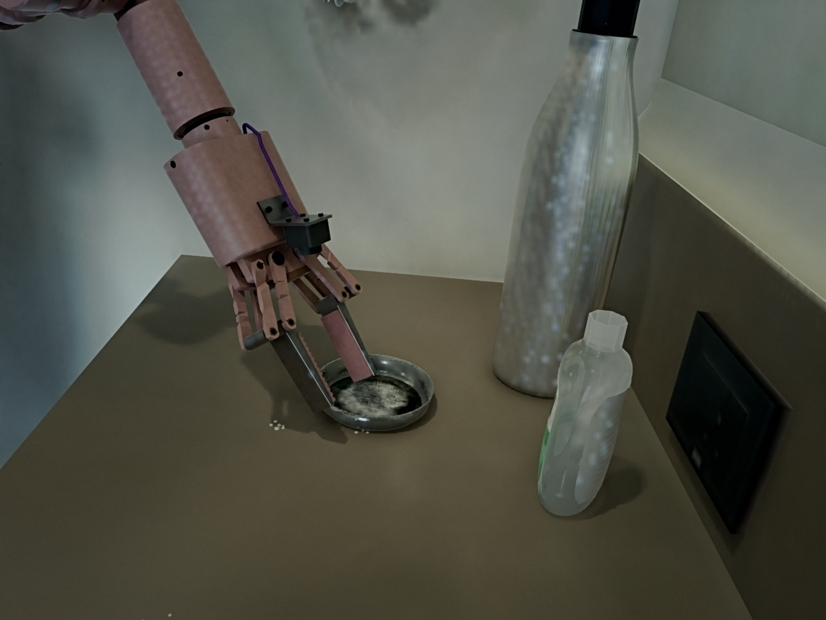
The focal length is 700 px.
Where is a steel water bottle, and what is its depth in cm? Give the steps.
Location: (542, 255)
Edges: (518, 183), (629, 206)
Size in pixels = sqrt((629 - 518)^2 + (206 - 183)^2) = 113 px
Real size: about 8.7 cm
Depth = focal length * real size / size in pixels = 700 * 8.7 / 113 = 53.9 cm
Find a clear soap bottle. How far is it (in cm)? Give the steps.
Location: (581, 449)
Edges: (558, 515), (611, 311)
Size in pixels = sqrt((611 - 558)^2 + (515 - 311)^2) = 211 px
Real size: about 13.8 cm
Depth = focal length * real size / size in pixels = 700 * 13.8 / 211 = 45.8 cm
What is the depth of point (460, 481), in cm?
49.3
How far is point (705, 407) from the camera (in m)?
0.466
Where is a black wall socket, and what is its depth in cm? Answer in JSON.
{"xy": [749, 426], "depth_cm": 41.0}
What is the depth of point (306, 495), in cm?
46.5
